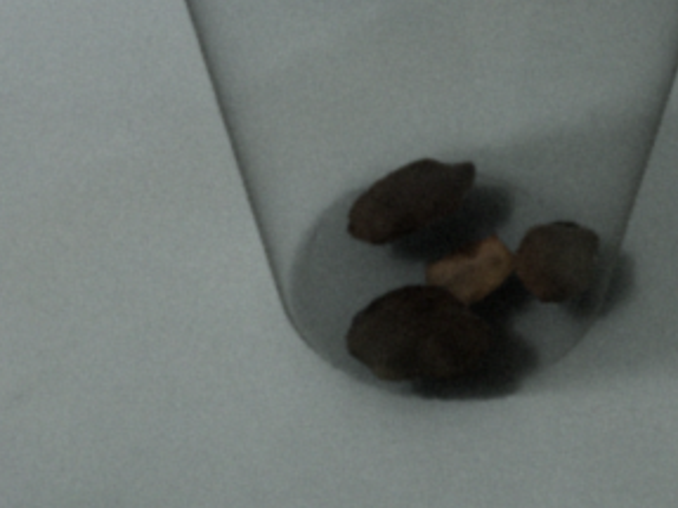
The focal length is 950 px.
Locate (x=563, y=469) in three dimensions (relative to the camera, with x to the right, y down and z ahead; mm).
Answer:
(43, 41, 178)

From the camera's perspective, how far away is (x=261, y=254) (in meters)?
0.223

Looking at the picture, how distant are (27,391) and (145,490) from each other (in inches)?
1.43

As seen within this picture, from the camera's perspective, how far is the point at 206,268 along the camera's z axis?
0.726 ft

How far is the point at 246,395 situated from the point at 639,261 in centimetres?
9.2

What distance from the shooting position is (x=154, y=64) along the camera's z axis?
27.7 centimetres

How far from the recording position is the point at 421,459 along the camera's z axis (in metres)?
0.182

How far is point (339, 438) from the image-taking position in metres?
0.187

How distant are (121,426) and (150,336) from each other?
2.2cm

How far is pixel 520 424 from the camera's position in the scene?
0.610ft

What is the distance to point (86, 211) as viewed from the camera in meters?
0.237

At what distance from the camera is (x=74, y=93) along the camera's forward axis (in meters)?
0.270

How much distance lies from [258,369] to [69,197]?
0.242 feet

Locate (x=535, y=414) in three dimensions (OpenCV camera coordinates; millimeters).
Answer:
(39, 32, 187)

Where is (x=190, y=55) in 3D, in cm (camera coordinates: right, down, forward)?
(-4.2, -5.7, 27.9)

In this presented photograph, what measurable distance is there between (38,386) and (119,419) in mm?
20

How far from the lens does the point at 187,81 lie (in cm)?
27.1
